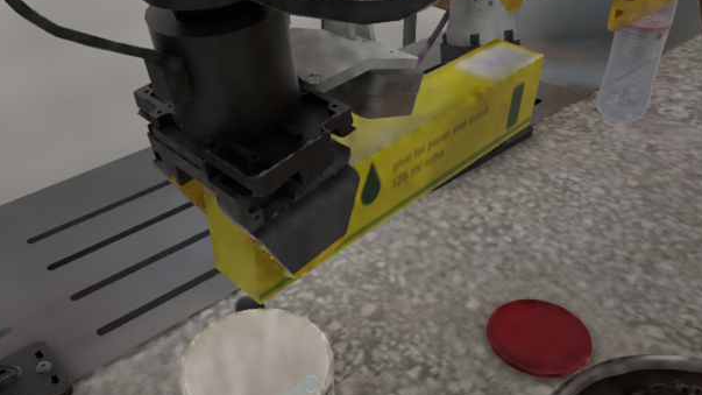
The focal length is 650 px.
the drinking straw at x=306, y=385 distance from lens:
329 millimeters
the point at x=653, y=393 distance from lens:
335 millimeters
further back: the point at x=284, y=148 or the point at x=21, y=288:
The point at x=21, y=288
the red round coaster at x=519, y=331/the point at x=160, y=28 farther from lens:
The red round coaster at x=519, y=331
real distance the drinking straw at x=306, y=385 to the red round coaster at x=519, y=331:
290 millimeters
the point at x=530, y=6 range from camera:
1247 millimeters
camera range to the point at x=261, y=78:
258 millimeters
